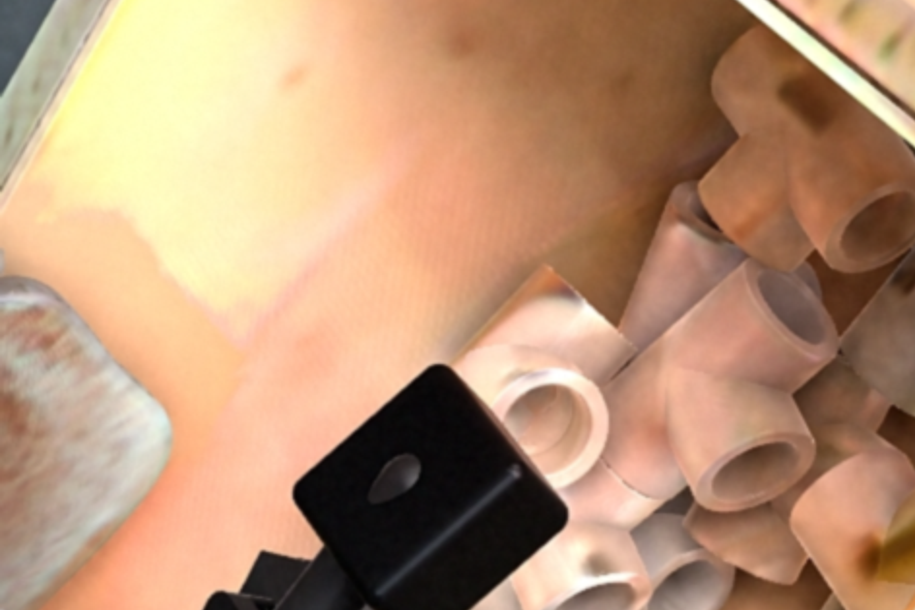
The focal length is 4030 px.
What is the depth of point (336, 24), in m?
0.964
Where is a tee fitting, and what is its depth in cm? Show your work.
Position in the image: (751, 434)
Endpoints: (636, 491), (830, 317)
Size in the image = √((830 − 636)² + (491 − 317)²) = 261 px
True size ≈ 6.7 cm
Distance from the camera = focal length × true size / size in the image = 4030 × 6.7 / 261 = 103.5 cm
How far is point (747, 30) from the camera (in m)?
1.048
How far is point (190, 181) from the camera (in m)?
0.964
